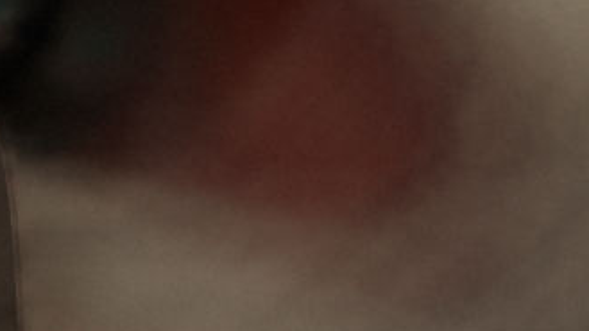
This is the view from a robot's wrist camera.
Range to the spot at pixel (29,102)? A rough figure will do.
46 cm

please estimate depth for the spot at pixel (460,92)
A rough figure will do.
30 cm

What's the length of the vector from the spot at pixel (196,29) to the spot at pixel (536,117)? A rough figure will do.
14 cm

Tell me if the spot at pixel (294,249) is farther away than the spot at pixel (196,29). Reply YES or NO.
NO

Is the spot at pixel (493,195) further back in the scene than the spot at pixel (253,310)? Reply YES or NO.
NO

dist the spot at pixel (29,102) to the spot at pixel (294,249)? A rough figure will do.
16 cm

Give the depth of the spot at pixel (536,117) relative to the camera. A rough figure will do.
28 cm

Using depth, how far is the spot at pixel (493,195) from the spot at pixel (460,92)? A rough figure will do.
3 cm

